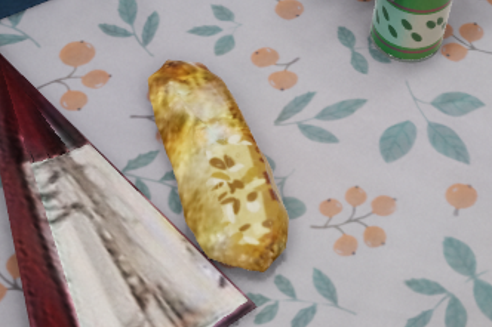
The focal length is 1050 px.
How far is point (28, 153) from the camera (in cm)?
81.9
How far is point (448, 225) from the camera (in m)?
0.834
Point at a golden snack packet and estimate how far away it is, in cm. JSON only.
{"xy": [248, 196], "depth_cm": 80.1}
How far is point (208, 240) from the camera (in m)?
0.786
